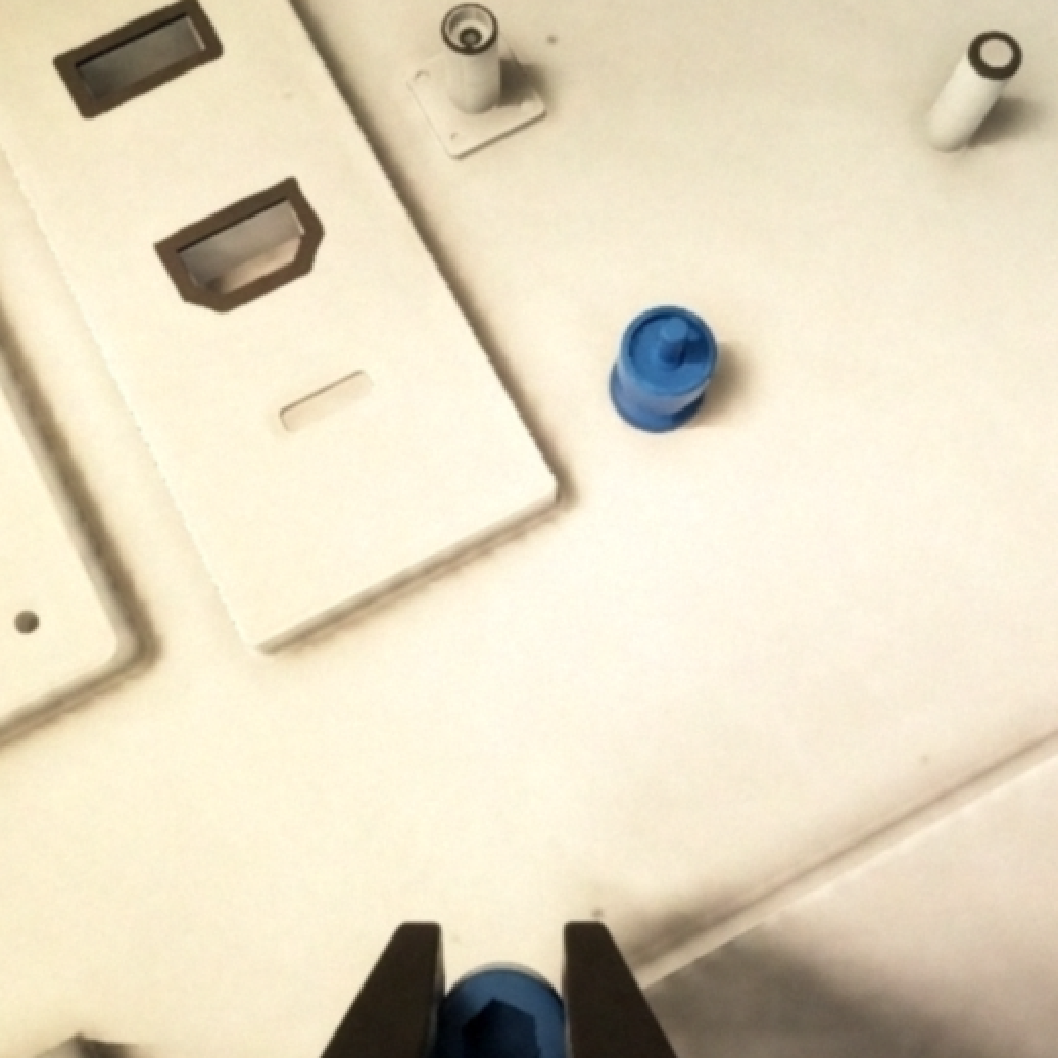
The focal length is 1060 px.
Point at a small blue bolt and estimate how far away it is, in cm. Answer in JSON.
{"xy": [487, 1038], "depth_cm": 10.0}
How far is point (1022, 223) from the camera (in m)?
0.168
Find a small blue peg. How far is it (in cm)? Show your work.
Location: (648, 393)
Edges: (642, 430), (683, 308)
Size in the image = √((683 - 642)² + (430 - 308)²) = 129 px
Physical size ≈ 1.9 cm
Depth = focal length · physical size / size in the image = 1060 · 1.9 / 129 = 15.6 cm
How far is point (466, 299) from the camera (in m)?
0.166
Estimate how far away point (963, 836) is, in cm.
13.8
